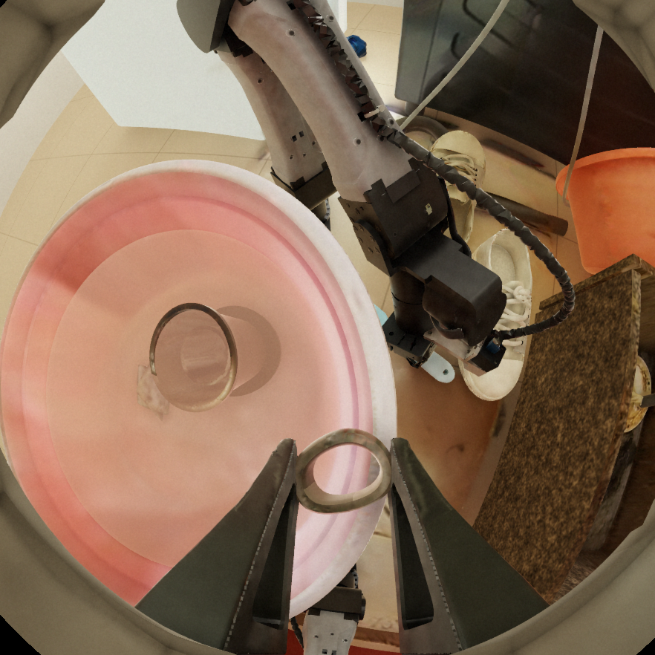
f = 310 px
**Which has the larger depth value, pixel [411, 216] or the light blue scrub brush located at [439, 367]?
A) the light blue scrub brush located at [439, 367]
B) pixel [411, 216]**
A

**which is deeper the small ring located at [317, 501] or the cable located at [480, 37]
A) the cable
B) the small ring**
A

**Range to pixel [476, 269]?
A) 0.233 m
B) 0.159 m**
A

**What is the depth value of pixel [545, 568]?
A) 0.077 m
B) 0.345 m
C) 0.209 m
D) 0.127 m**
C

